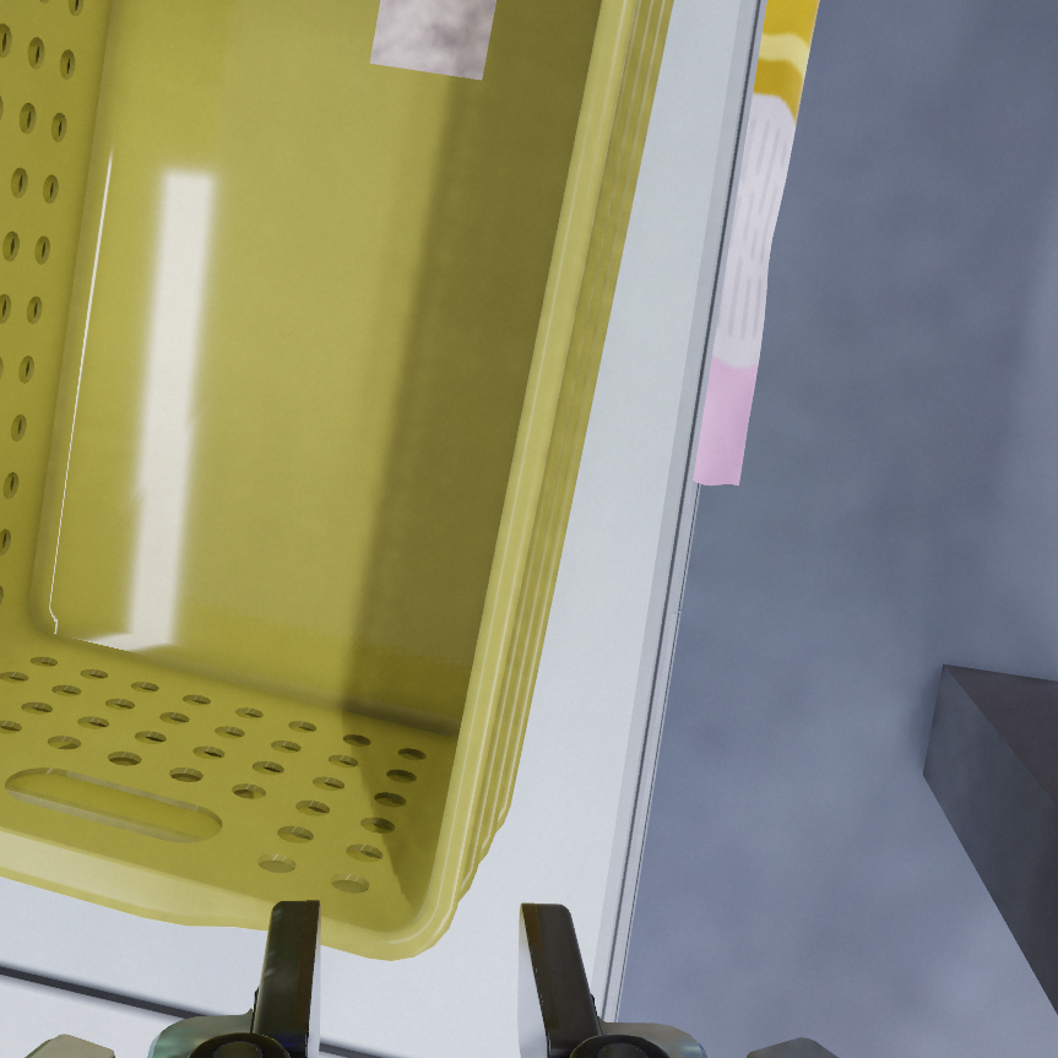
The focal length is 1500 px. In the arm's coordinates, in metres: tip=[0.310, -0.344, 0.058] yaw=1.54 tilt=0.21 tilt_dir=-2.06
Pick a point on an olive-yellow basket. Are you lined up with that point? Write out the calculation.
Olive-yellow basket: pixel (384, 313)
Where the gripper would land: (499, 757)
Gap right in the picture ≈ -0.042 m
Gap up in the picture ≈ 0.092 m
Picture right, in the arm's axes = (cos(yaw), sin(yaw)) = (cos(1.54), sin(1.54)) = (0.031, 1.000)
Picture up, in the arm's axes = (-sin(yaw), cos(yaw)) = (-1.000, 0.031)
Move = gap right * picture right + gap up * picture up = -0.042 * (0.031, 1.000) + 0.092 * (-1.000, 0.031) = (-0.093, -0.039) m
Target = tip + move = (0.310, -0.344) + (-0.093, -0.039) = (0.217, -0.383) m
Distance to move = sqrt((-0.093)^2 + (-0.039)^2) = 0.101 m
Lined up (within 0.02 m)? 0.101 >= 0.02, so no
